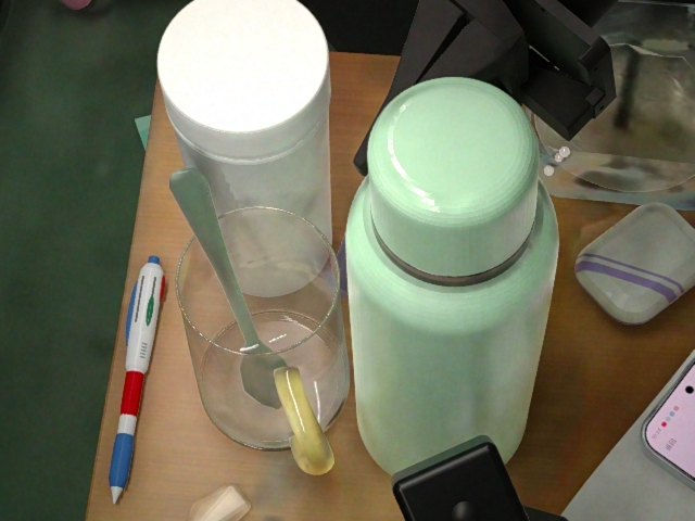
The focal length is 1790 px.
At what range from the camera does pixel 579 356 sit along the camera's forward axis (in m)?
0.865

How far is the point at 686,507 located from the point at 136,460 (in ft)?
0.848

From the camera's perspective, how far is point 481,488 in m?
0.656

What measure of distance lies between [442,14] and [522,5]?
38 millimetres

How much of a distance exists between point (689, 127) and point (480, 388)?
23.1cm

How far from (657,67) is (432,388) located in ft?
0.871

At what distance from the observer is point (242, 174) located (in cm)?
75.7

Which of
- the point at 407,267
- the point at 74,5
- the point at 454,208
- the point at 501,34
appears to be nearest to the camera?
the point at 454,208

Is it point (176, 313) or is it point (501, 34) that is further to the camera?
point (176, 313)

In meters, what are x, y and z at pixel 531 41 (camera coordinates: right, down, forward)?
(0.080, -0.096, 0.781)

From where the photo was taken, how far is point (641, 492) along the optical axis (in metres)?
0.827

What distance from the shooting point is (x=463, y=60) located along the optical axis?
2.378 feet

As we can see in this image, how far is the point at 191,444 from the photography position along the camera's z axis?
2.792 ft

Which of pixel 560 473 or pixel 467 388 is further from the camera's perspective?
pixel 560 473

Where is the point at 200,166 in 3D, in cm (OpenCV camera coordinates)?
(-6.3, -4.0, 76.7)

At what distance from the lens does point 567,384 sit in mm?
859

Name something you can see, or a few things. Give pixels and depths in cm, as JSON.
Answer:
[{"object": "green long spoon", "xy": [188, 199], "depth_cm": 74.4}, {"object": "mint green thermos", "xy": [455, 382], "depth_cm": 71.6}, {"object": "white earbud case", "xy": [661, 240], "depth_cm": 86.7}]

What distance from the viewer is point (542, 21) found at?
74.0cm
